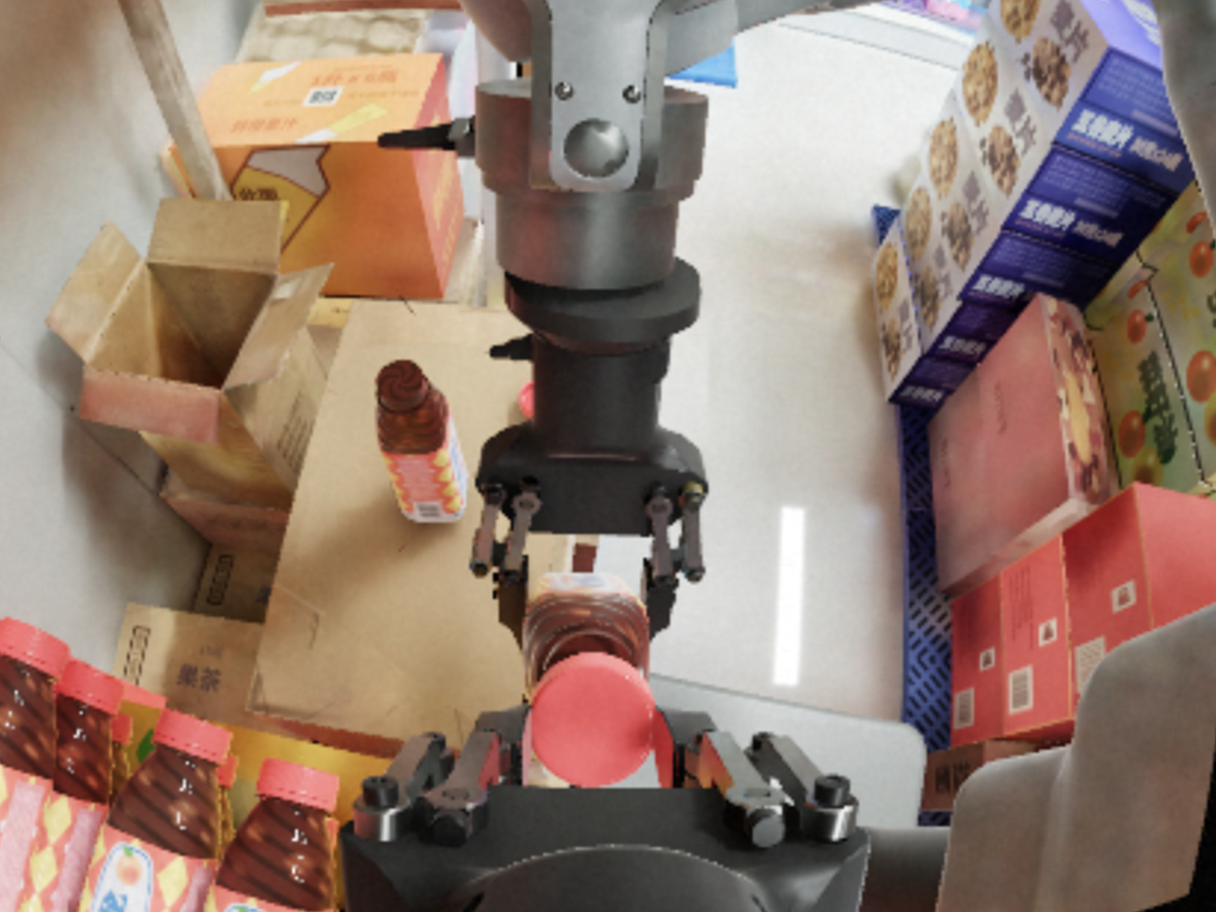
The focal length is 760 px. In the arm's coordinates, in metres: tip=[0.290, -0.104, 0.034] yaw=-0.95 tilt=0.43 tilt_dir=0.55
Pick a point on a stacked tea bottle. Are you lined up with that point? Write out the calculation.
Stacked tea bottle: pixel (284, 875)
Where the gripper would land: (587, 721)
Offset right in the picture ~ -0.129 m
Offset up in the picture ~ -0.069 m
Picture right, in the arm's axes = (cos(yaw), sin(yaw)) = (cos(-0.95), sin(-0.95)) = (0.582, -0.813)
Picture up, in the arm's axes = (-sin(yaw), cos(yaw)) = (0.813, 0.582)
Move = offset right * picture right + offset up * picture up = -0.129 * (0.582, -0.813) + (-0.069) * (0.813, 0.582) = (-0.131, 0.065) m
Goal = tip + move = (0.290, -0.104) + (-0.131, 0.065) = (0.159, -0.039) m
Distance to move = sqrt((-0.131)**2 + 0.065**2) = 0.146 m
Lined up (within 0.02 m)? 0.146 >= 0.02, so no
